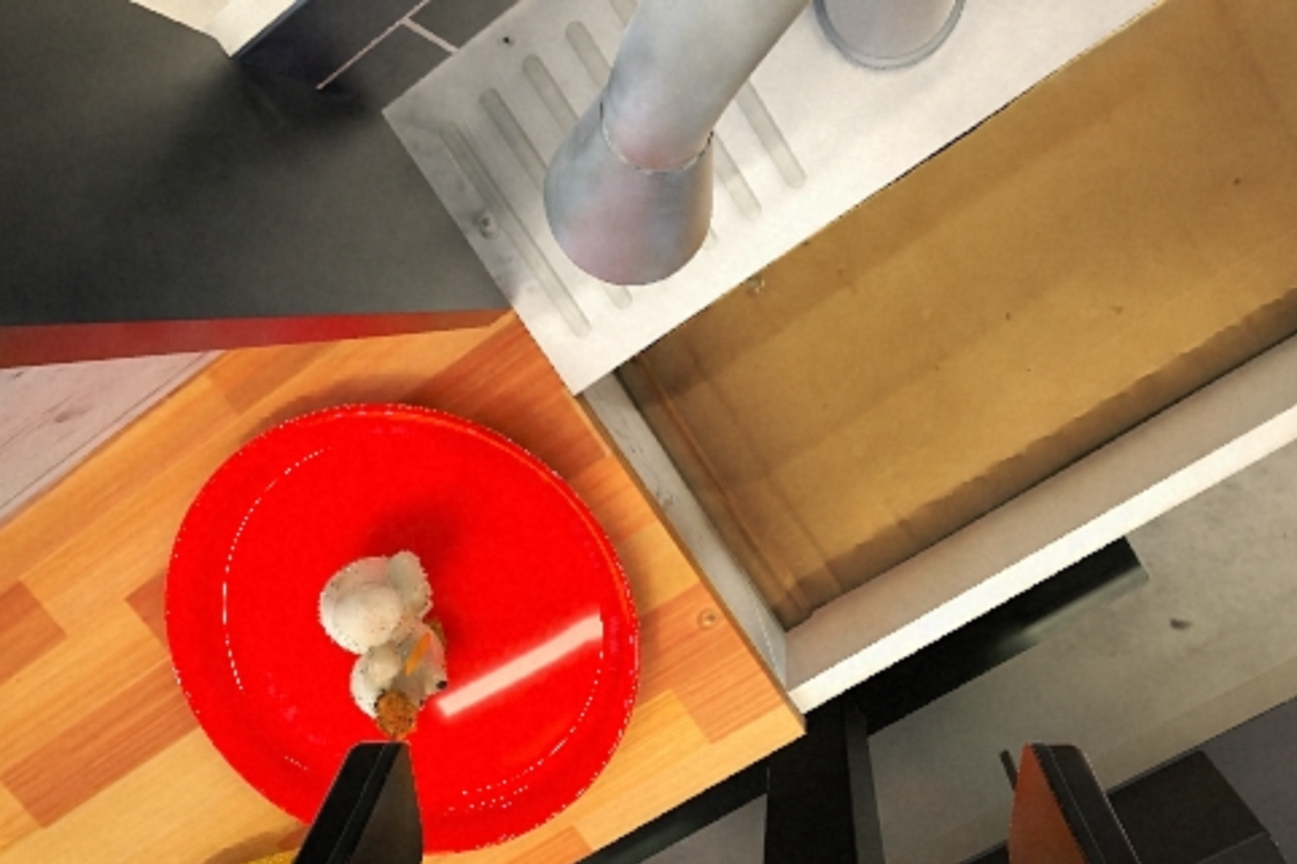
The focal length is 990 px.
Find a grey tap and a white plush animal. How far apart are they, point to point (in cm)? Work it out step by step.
Grey tap: pixel (671, 98), depth ≈ 15.0 cm
White plush animal: pixel (388, 617), depth ≈ 33.5 cm
Difference in the image plane ≈ 13.9 cm
Depth difference = 33.5 − 15.0 = 18.5 cm
Distance = √(difference in the image plane² + depth difference²) = √(13.9² + 18.5²) = 23.1 cm
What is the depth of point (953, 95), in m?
0.33
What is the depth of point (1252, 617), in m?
0.95
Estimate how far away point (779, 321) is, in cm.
45.3
